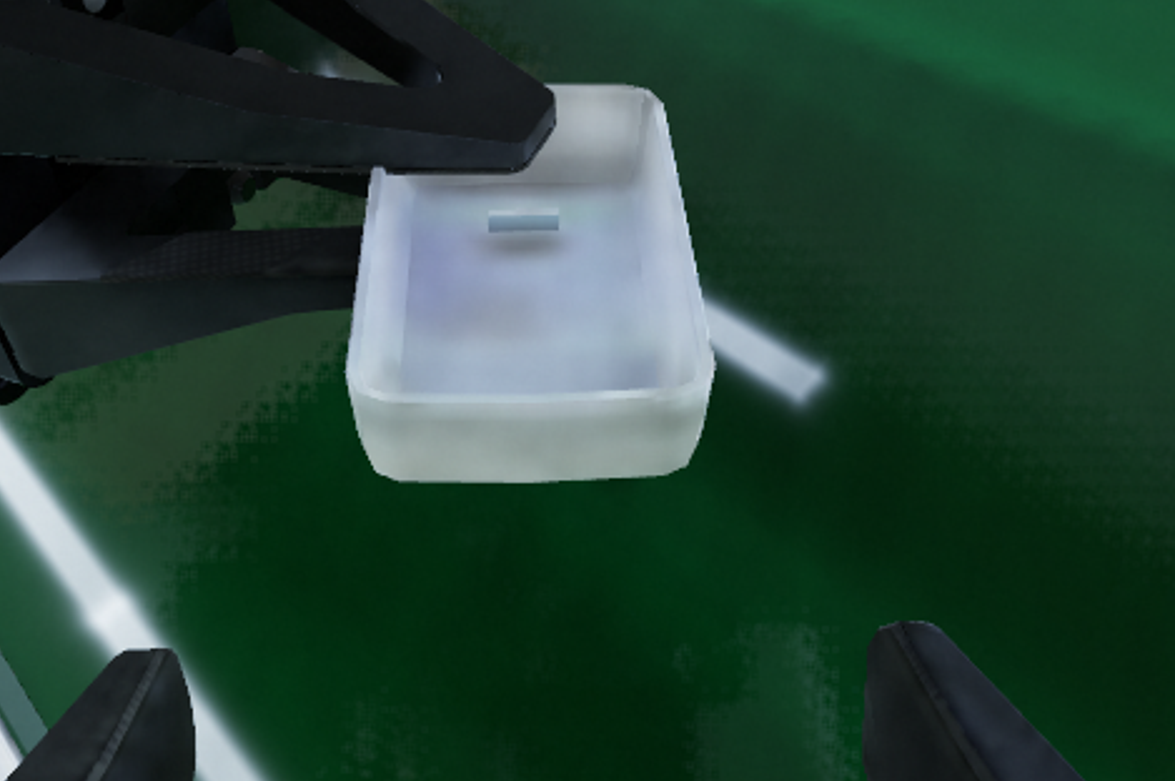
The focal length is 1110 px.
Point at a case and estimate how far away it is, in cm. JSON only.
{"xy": [514, 271], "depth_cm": 15.1}
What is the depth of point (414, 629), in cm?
24.7
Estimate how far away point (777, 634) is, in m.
0.223
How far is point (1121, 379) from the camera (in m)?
0.232
